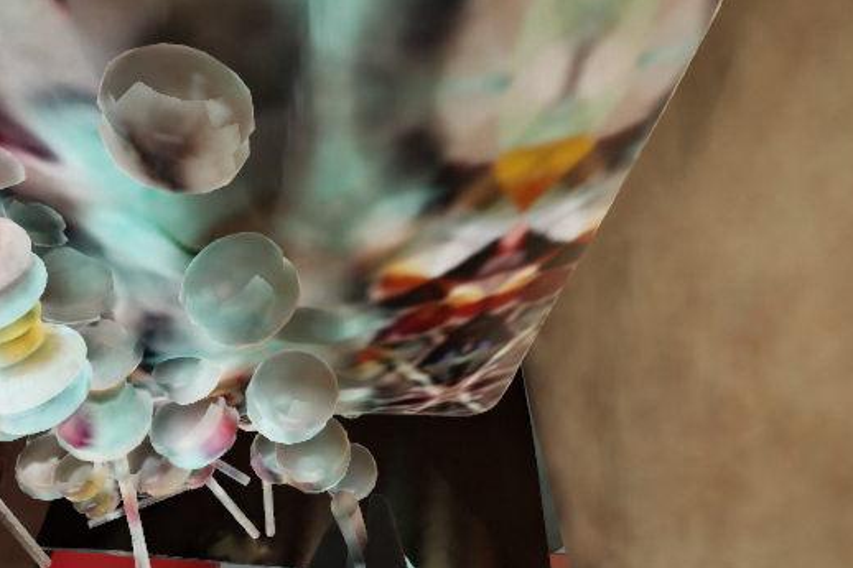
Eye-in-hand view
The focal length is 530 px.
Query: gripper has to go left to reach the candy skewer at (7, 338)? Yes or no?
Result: yes
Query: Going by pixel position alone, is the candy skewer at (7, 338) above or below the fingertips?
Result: above
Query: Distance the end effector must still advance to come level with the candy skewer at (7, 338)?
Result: 27 millimetres
